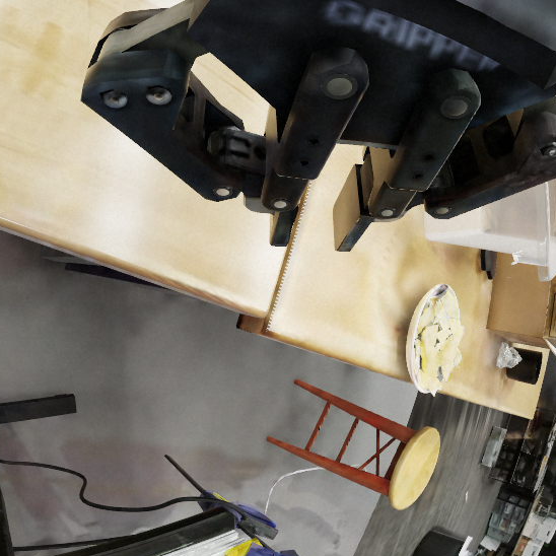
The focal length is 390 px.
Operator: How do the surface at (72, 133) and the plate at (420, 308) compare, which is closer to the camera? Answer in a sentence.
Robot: The surface at (72, 133) is closer.
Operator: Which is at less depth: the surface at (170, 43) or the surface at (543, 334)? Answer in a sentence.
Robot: It's the surface at (170, 43).
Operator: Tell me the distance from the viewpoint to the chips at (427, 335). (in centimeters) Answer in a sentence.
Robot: It's about 44.1cm away.
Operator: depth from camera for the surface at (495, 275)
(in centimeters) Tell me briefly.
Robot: Looks like 67.2cm.
